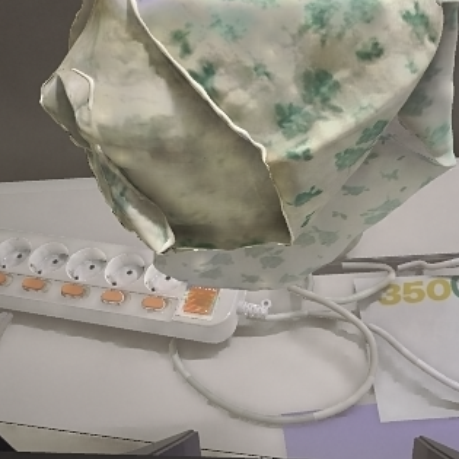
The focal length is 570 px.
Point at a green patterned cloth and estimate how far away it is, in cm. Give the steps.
Position in the image: (179, 131)
Opposite edges: (39, 101), (393, 119)
Apparent size = √((393 − 39)² + (119 − 101)²) = 354 px
True size ≈ 13.2 cm
Distance = focal length × true size ÷ apparent size = 570 × 13.2 ÷ 354 = 21.3 cm
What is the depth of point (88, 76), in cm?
20.1
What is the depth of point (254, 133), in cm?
20.2
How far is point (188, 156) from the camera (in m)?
0.211
